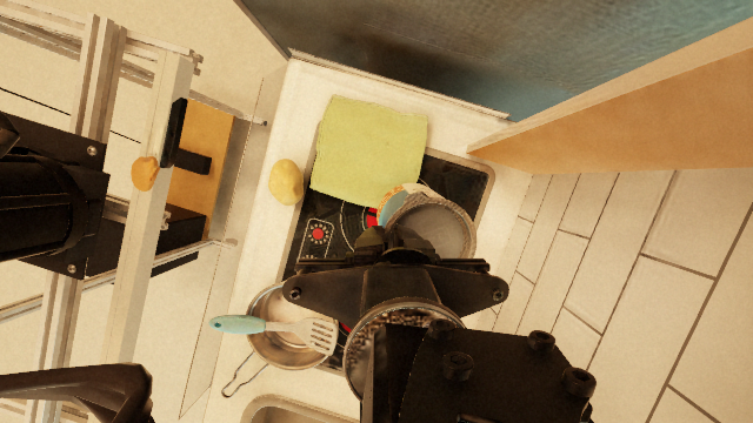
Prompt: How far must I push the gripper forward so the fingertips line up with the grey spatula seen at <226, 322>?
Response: Approx. 7cm.

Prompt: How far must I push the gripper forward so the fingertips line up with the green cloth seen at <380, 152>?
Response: Approx. 11cm.

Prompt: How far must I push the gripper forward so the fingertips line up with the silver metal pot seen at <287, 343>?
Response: Approx. 10cm.

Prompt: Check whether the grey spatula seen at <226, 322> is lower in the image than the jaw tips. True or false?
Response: True.

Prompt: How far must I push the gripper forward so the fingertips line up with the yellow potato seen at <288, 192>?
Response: Approx. 9cm.

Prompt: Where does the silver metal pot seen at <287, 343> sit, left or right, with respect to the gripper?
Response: Left.

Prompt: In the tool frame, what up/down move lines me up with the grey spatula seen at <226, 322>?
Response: Down by 10cm.

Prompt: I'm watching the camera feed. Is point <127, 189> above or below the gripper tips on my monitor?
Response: Above.

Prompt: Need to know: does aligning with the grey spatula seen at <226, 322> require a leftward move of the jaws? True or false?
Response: True.

